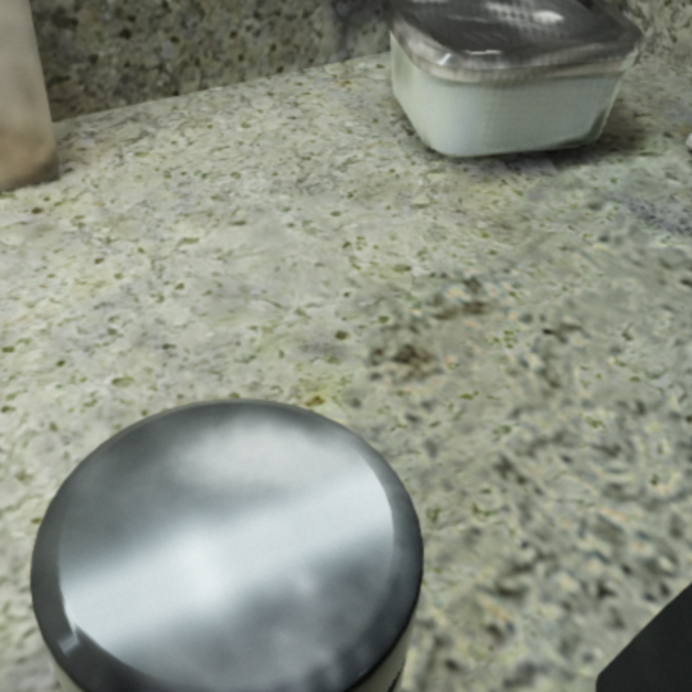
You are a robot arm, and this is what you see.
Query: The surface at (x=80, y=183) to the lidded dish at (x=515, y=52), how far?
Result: Approximately 9.9 in.
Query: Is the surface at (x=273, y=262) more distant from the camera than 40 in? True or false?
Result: False.
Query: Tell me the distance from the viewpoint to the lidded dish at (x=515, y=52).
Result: Approximately 17.8 in.
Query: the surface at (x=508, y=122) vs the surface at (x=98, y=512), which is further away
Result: The surface at (x=508, y=122).
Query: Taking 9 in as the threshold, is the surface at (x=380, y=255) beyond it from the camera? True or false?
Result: True.
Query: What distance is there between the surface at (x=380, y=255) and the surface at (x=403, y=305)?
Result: Approximately 1.6 in.
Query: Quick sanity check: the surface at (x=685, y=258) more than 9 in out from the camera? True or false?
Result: True.
